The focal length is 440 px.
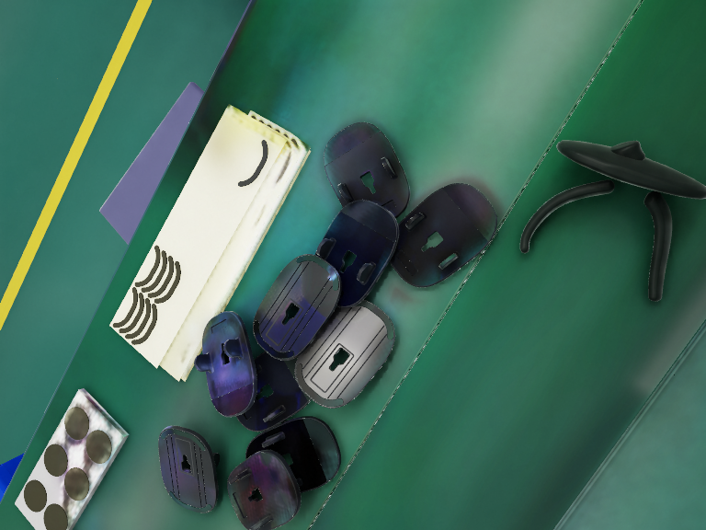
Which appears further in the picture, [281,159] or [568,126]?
[281,159]

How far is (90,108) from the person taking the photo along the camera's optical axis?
1665 millimetres

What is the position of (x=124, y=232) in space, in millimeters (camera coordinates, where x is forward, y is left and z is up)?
(992, 511, 73)

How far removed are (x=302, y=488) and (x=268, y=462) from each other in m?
0.058

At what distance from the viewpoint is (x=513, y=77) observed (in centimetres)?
48.5

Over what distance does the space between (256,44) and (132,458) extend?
0.598 m

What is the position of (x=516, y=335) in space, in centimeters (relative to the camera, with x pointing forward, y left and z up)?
(48.2, -17.7, -7.6)

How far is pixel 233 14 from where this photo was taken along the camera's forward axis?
1.480 metres

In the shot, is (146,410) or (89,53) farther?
(89,53)

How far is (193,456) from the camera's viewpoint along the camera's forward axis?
1.836ft

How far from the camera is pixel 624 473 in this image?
44.3 cm

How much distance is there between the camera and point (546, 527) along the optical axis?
467 millimetres

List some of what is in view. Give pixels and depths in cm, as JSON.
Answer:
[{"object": "cream yellow sheets", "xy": [210, 231], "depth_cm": 59.0}]

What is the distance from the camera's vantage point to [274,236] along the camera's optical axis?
571 millimetres

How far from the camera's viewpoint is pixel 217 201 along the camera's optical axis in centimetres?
58.8

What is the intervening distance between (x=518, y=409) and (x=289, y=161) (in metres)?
0.395

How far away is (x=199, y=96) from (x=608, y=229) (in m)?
0.824

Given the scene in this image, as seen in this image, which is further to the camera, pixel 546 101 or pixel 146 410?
pixel 146 410
